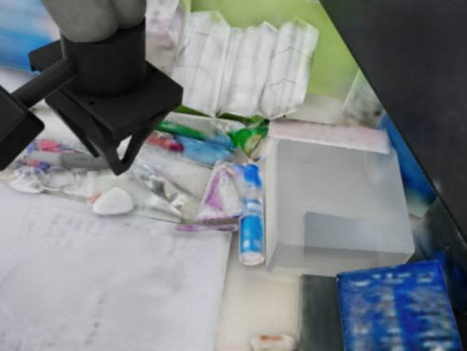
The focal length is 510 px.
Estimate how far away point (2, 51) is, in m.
0.53
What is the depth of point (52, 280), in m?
0.43
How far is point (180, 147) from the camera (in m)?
0.54
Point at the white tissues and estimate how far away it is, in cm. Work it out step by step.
Location: (279, 65)
Opposite edges: (175, 61), (310, 72)
Apparent size = √((310 - 175)² + (72 - 61)²) = 135 px
Actual size ≈ 14.1 cm
Distance from the camera = focal length · actual size / apparent size = 510 · 14.1 / 135 = 53.3 cm
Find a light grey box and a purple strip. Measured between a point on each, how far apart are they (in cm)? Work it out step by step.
Light grey box: pixel (365, 223), depth ≈ 46.4 cm
Purple strip: pixel (220, 228), depth ≈ 49.2 cm
Gap across the image ≈ 13.4 cm
Depth gap = 49.2 - 46.4 = 2.8 cm
Straight-line distance = √(gap across the image² + depth gap²) = √(13.4² + 2.8²) = 13.7 cm
